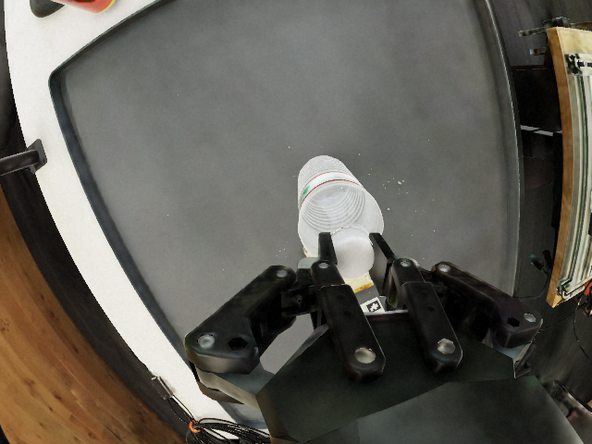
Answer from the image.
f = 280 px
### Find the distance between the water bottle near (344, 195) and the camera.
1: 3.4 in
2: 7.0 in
2

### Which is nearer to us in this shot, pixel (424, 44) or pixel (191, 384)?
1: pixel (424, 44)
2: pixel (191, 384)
1

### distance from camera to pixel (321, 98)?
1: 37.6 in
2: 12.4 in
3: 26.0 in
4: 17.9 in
2

